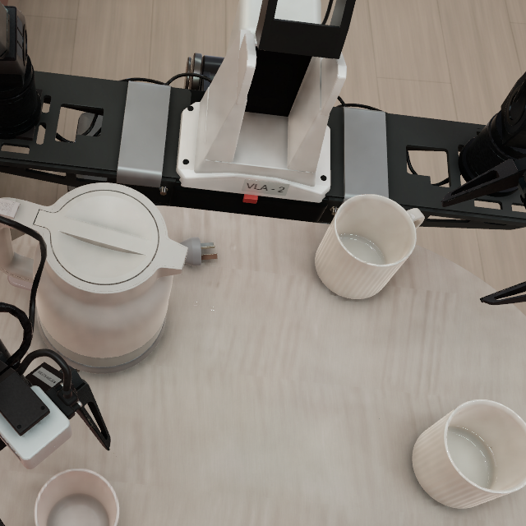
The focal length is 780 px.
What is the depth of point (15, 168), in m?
1.04
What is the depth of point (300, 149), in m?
0.93
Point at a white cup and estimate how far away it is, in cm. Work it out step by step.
Location: (472, 471)
Edge pixels: (443, 504), (508, 407)
Span in the image = sqrt((508 - 443)**2 + (504 - 407)**2) = 117 px
Actual span ~ 12.1 cm
Depth = focal length * actual span / span in the image = 780 * 12.1 / 117 = 80.7 cm
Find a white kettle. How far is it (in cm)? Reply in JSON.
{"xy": [96, 256], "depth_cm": 72.4}
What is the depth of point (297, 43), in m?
0.79
